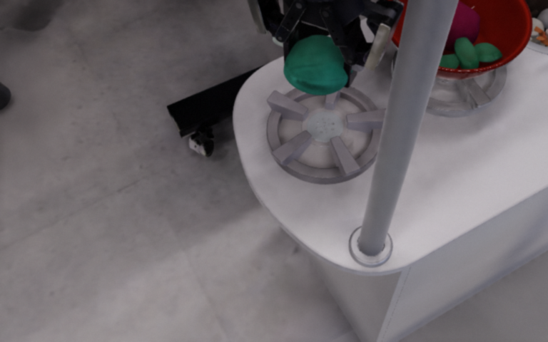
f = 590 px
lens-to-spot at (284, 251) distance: 1062 mm
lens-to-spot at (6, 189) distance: 1165 mm
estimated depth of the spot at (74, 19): 1385 mm
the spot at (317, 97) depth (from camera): 687 mm
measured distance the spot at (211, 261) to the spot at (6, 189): 450 mm
